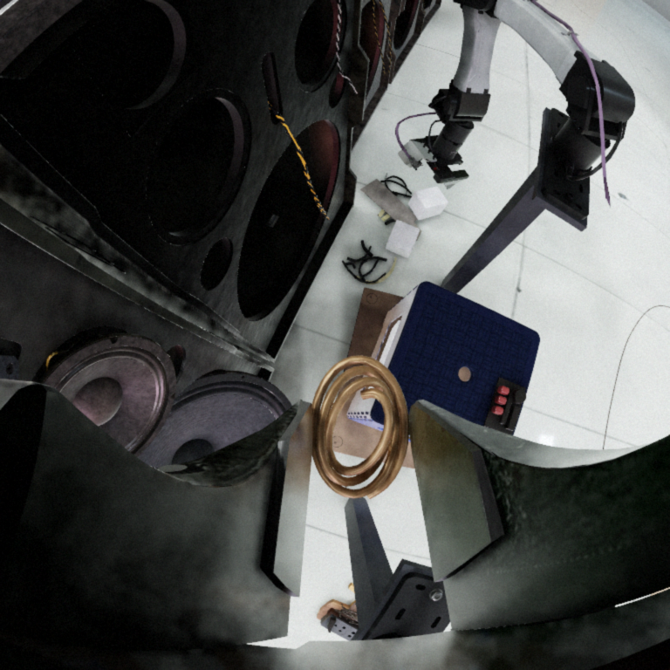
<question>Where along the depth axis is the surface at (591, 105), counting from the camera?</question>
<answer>Its depth is about 0.239 m.</answer>
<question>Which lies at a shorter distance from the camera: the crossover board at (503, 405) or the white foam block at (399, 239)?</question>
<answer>The crossover board is closer.</answer>
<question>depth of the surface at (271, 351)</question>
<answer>Approximately 0.841 m.</answer>
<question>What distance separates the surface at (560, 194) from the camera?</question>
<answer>I'd say 0.323 m.</answer>
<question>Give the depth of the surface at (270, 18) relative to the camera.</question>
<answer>Approximately 0.232 m.</answer>
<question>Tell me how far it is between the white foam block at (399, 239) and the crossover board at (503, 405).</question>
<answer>Just about 0.529 m.</answer>
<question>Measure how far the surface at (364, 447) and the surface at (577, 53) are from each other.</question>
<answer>Approximately 0.827 m.</answer>
